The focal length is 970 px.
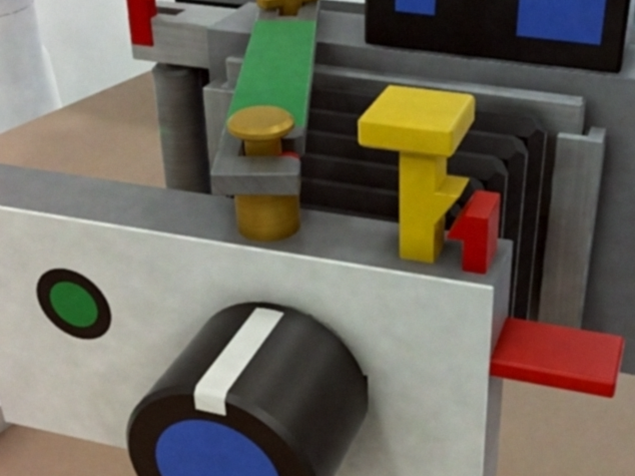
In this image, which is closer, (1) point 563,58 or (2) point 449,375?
(2) point 449,375

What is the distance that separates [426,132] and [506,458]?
10.23 inches

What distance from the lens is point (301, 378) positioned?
0.510 feet

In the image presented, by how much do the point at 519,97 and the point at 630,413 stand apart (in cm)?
23.3

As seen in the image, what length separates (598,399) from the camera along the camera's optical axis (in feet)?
1.326

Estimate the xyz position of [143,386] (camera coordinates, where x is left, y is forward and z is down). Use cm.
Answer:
(3.4, 19.2, 2.9)

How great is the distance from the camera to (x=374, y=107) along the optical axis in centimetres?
15.0

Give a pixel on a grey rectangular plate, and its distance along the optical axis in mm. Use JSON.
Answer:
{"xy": [135, 287], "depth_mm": 180}

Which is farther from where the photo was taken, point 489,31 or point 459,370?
point 489,31

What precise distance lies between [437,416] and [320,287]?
31 mm

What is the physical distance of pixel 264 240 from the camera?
167mm

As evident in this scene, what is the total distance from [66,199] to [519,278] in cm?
10.1

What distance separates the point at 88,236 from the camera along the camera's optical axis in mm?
178

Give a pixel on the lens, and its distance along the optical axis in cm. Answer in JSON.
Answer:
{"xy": [294, 421], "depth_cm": 14.9}

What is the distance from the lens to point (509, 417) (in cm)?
39.6

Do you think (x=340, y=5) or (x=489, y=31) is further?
(x=340, y=5)

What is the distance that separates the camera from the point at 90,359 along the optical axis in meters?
0.194

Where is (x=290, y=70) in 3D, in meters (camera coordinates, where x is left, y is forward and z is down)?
(0.005, 0.196, -0.034)

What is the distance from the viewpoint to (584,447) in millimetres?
378
